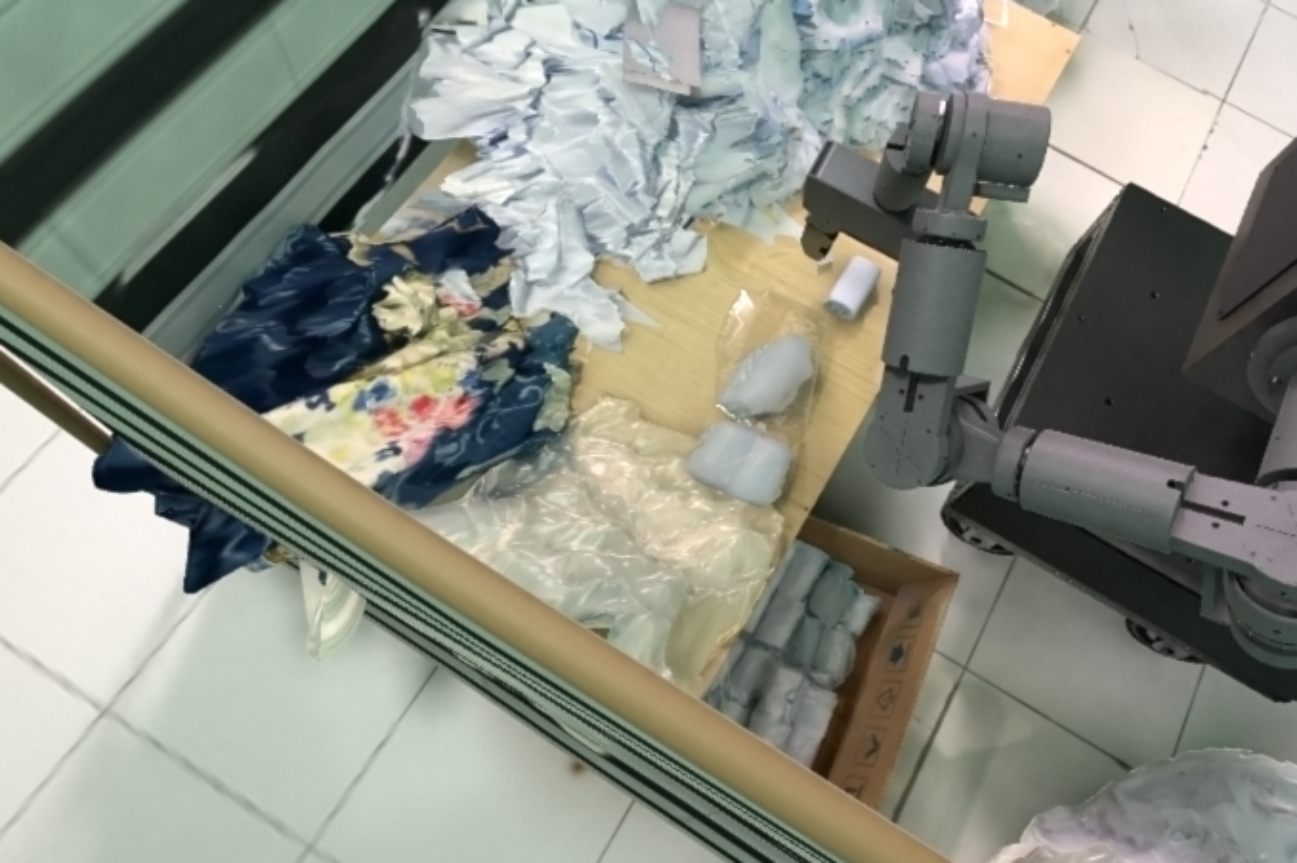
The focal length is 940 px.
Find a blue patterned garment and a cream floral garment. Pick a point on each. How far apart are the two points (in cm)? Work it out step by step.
Blue patterned garment: at (514, 419), depth ~ 112.9 cm
Cream floral garment: at (363, 428), depth ~ 107.9 cm
Offset in the image plane ~ 16.2 cm
Depth offset = 112.9 - 107.9 = 5.0 cm
Total distance = sqrt(offset in the image plane**2 + depth offset**2) = sqrt(16.2**2 + 5.0**2) = 17.0 cm
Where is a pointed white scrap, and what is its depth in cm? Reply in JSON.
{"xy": [596, 317], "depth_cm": 121.9}
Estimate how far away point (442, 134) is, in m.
1.243
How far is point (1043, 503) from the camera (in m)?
0.803
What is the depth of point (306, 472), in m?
0.307
